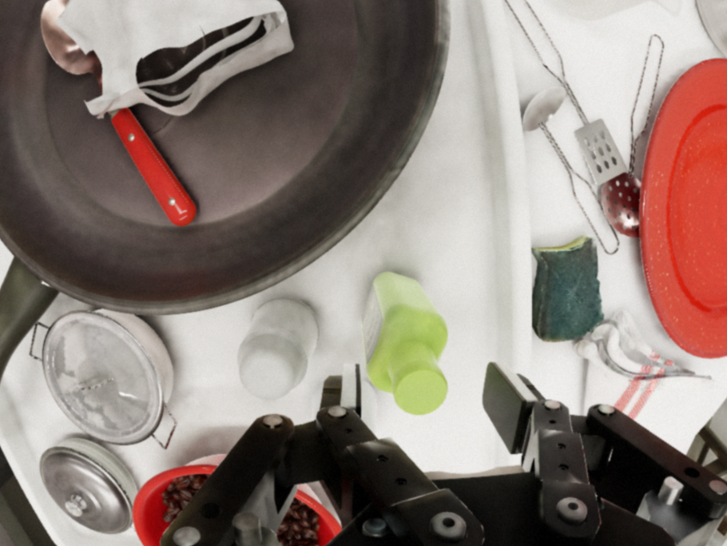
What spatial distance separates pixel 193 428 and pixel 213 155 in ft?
0.650

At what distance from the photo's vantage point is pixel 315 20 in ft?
0.728

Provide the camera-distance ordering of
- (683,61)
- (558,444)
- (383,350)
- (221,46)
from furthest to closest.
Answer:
(683,61), (221,46), (383,350), (558,444)

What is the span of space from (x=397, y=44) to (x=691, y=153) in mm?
249

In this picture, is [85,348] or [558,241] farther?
[558,241]

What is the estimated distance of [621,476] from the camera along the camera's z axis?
0.097 m

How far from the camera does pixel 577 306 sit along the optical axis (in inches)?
10.19

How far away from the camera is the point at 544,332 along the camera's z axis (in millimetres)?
264

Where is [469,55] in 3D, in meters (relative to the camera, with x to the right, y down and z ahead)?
(0.067, -0.137, 0.233)

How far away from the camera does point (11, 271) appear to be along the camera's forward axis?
0.202 metres

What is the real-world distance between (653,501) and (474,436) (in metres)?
0.225

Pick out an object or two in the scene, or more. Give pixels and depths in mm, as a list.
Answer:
- green bottle [394,318]: 182 mm
- round lidded container [66,469]: 250 mm
- skimmer [629,204]: 257 mm
- red handled utensil [176,213]: 232 mm
- towel [115,5]: 165 mm

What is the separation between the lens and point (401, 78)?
0.702 feet

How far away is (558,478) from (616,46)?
0.988 ft

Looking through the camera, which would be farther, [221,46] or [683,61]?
[683,61]

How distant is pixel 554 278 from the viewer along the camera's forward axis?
0.256 meters

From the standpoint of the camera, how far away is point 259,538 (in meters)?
0.072

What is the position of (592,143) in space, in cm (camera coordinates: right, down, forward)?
(15.7, -8.9, 24.8)
